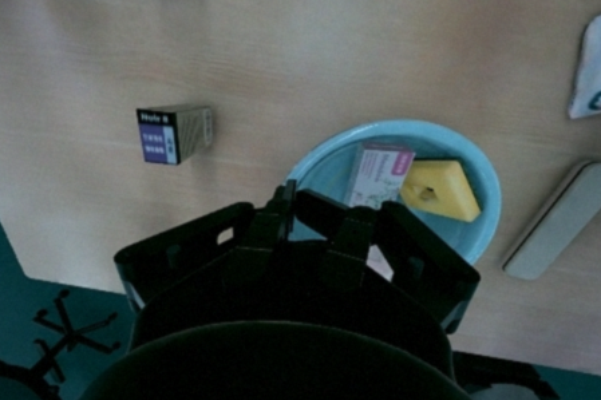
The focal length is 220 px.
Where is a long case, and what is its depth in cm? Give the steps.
Pixel: (561, 221)
Opposite edges: (545, 203), (578, 232)
Size in pixels = sqrt((578 - 545)**2 + (232 - 203)**2) = 44 px
Physical size ~ 5.4 cm
Depth = focal length * physical size / size in pixels = 220 * 5.4 / 44 = 27.0 cm
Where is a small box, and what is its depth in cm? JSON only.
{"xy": [185, 127], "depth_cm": 21.1}
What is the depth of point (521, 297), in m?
0.349
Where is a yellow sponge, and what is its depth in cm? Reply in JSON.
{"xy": [426, 182], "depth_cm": 22.7}
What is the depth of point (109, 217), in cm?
35.4
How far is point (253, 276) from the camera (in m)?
0.058
